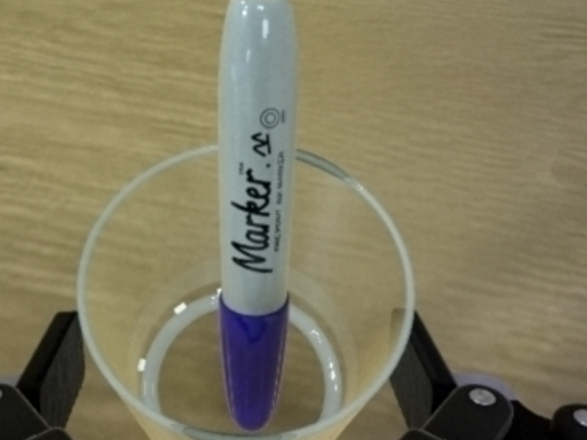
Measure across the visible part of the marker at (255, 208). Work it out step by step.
Actual span ≈ 1.9 cm
Opposite edges: (220, 208), (293, 208)
Span in the image = 293 - 220 = 73 px
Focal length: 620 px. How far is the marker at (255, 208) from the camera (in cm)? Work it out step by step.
Distance from the camera = focal length * actual span / span in the image = 620 * 1.9 / 73 = 16.1 cm
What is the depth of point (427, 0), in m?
0.349
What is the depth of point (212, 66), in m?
0.320
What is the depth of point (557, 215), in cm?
26.5
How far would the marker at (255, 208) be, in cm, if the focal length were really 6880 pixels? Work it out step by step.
Distance from the camera = focal length * actual span / span in the image = 6880 * 1.9 / 73 = 179.1 cm
